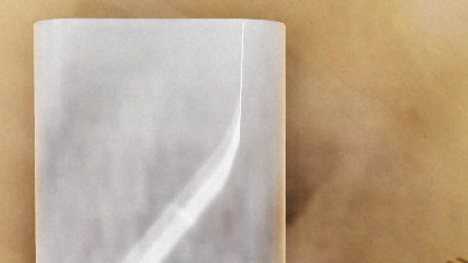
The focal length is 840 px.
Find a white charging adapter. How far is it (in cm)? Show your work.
Location: (173, 138)
Edge pixels: (34, 189), (285, 189)
Size in the image = 285 - 34 = 251 px
Physical size: about 4.1 cm
Depth = focal length * physical size / size in the image = 840 * 4.1 / 251 = 13.7 cm
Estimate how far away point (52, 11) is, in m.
0.160
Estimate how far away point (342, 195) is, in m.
0.163
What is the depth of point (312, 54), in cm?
16.2
